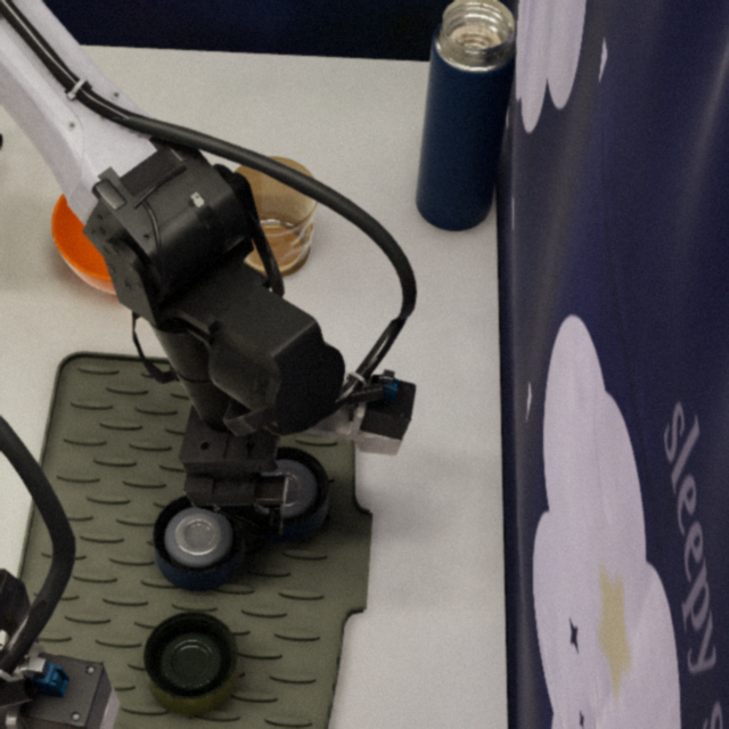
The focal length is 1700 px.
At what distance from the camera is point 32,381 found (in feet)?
4.318

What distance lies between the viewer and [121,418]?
1.299m

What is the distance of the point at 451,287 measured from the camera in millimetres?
1382

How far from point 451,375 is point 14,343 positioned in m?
0.345

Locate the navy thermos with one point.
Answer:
[472, 91]

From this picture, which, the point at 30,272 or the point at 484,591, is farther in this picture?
the point at 30,272

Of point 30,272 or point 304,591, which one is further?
point 30,272

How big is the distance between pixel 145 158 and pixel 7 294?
0.435 meters

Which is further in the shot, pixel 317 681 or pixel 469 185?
pixel 469 185

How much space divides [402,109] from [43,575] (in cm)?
52.9

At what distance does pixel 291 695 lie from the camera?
1181mm

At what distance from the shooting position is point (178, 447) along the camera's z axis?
1287mm

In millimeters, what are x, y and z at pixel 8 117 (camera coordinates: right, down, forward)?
(-307, -212, 1461)

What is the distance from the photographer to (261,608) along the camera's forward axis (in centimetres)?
121.3

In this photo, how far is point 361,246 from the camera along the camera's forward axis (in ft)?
4.598

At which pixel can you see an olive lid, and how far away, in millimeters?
(191, 662), 1168 millimeters

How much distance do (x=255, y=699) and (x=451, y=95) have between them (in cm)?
46.9

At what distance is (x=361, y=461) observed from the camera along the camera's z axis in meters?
1.289

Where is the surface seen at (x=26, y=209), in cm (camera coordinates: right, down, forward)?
(-28.0, -12.9, 140.8)
